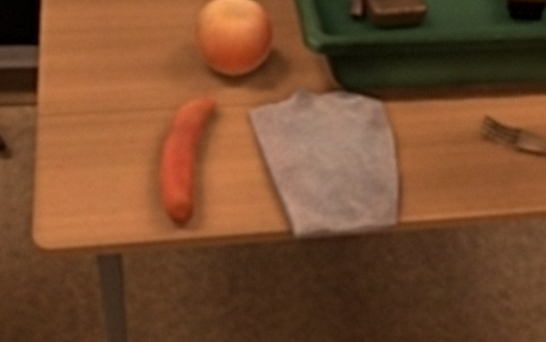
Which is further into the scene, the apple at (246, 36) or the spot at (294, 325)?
spot at (294, 325)
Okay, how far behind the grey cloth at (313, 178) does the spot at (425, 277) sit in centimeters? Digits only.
51.5
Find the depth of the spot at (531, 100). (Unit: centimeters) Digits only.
78.2
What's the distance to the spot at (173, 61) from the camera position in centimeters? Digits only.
76.9
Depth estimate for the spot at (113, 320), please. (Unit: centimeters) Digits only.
76.0
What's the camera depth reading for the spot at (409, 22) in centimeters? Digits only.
82.6
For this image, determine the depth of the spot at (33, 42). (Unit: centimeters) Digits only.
140.7
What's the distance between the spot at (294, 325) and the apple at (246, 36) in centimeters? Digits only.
51.4
